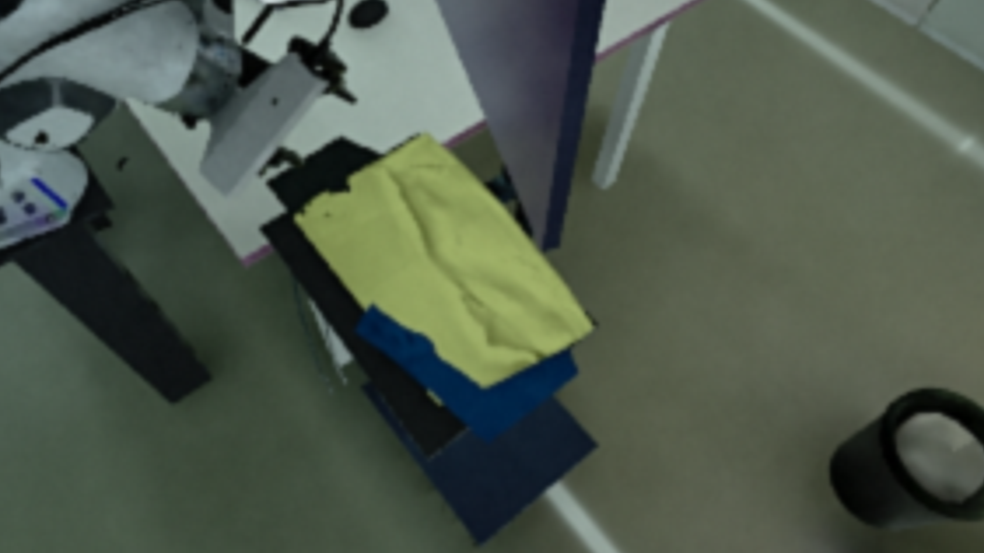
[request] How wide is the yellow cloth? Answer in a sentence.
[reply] I'd estimate 25.5 cm.
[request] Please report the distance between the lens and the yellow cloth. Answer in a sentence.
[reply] It's roughly 84.7 cm from the lens.
